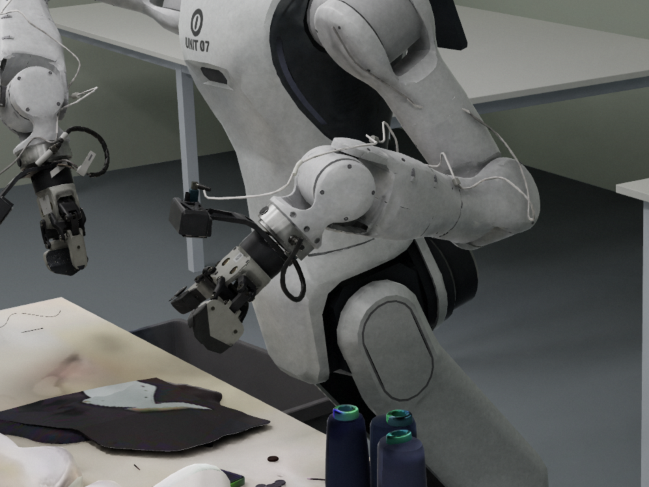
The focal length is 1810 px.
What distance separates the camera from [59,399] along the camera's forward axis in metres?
2.588

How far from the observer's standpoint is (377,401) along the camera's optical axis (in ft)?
8.447

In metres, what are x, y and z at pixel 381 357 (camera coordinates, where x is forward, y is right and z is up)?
(2.552, 0.080, -0.161)

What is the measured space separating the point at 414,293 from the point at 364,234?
0.436 m

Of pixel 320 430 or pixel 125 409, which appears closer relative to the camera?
pixel 125 409

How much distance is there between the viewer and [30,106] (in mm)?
2514

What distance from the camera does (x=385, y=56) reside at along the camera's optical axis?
225.9 centimetres

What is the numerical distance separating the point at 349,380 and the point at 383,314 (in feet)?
0.926

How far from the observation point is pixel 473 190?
7.501 ft

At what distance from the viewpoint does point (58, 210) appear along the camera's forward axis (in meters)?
2.521

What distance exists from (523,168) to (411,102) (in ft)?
0.612

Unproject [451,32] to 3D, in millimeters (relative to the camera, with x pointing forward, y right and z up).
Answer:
(2514, 176, 293)

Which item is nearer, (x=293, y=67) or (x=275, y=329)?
(x=293, y=67)

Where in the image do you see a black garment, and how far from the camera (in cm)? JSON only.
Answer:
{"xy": [54, 420], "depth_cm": 250.5}

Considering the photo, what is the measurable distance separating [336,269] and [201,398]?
278 mm

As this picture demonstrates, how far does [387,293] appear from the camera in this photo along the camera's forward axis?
8.328 ft

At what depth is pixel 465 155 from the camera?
2324mm

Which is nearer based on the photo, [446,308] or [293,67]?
[293,67]
